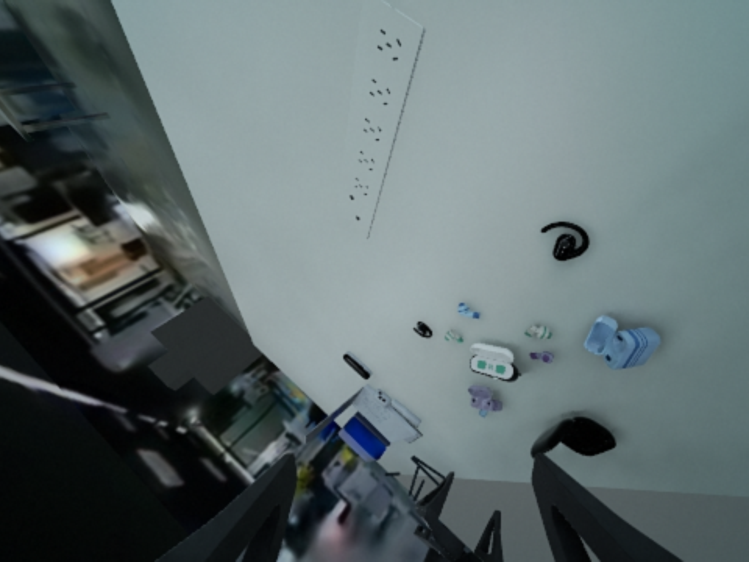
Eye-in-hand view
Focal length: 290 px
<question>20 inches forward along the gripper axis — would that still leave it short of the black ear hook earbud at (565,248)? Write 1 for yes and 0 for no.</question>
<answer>0</answer>
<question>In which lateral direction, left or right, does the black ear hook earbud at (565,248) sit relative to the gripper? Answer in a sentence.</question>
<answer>The black ear hook earbud at (565,248) is positioned to the gripper's right.</answer>
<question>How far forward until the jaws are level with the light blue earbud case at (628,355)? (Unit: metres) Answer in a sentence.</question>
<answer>For the fingertips to be even with the light blue earbud case at (628,355), the arm must advance 0.163 metres.</answer>
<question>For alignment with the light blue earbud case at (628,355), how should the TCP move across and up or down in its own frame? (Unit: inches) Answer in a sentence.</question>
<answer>To center the light blue earbud case at (628,355) on the tool axis, the gripper moves 8.3 inches right and 2.1 inches down.</answer>
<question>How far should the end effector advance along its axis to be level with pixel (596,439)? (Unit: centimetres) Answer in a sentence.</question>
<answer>Counting only the direction the gripper points, pixel (596,439) is ahead of the jaw tips by 24.2 centimetres.</answer>
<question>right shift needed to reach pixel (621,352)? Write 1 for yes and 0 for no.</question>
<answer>1</answer>
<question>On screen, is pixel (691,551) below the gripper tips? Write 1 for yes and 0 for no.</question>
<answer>1.</answer>
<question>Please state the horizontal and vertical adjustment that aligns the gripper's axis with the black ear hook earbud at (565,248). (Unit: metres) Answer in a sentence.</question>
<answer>To center the black ear hook earbud at (565,248) on the tool axis, the gripper moves 0.149 metres right and 0.044 metres up.</answer>
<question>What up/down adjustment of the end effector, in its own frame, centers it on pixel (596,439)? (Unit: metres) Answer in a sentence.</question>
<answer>The gripper's vertical error to pixel (596,439), expressed in its own frame, is 0.239 metres down.</answer>
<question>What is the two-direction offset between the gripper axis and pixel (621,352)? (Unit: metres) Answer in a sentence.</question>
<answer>In the end effector's frame, pointing the fingers straight at pixel (621,352) calls for a shift of 0.206 metres right and 0.052 metres down.</answer>
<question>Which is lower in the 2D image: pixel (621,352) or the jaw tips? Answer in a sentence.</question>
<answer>In the 2D image, the jaw tips appear lower than pixel (621,352).</answer>
